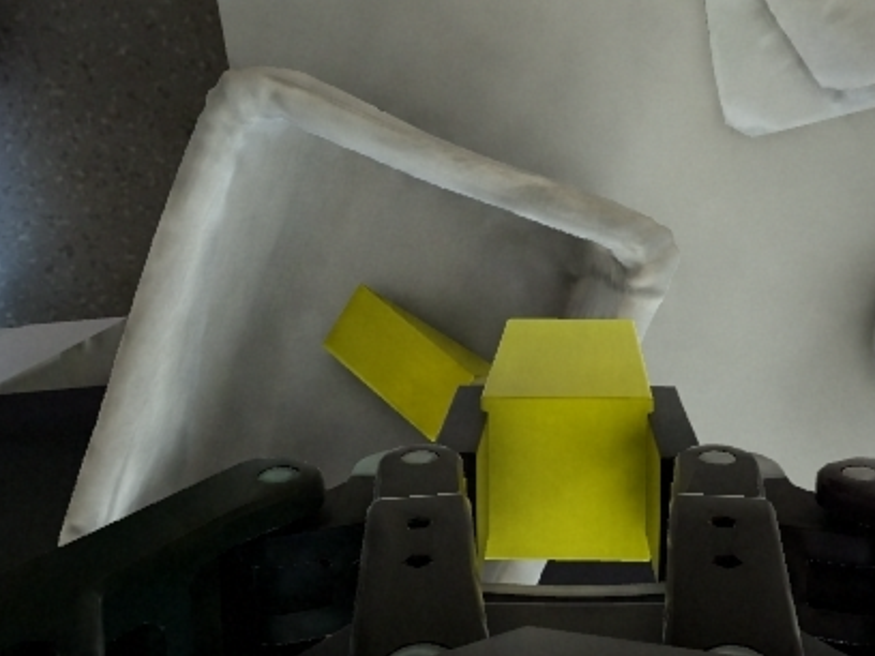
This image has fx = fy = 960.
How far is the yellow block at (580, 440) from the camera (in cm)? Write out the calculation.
Real size ≈ 2.7 cm
Edge pixels: (488, 440), (645, 440)
Size in the image = 645 - 488 = 157 px
Depth = focal length * real size / size in the image = 960 * 2.7 / 157 = 16.5 cm
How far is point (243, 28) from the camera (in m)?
0.359
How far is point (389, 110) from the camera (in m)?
0.362
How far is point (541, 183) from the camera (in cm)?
27.5
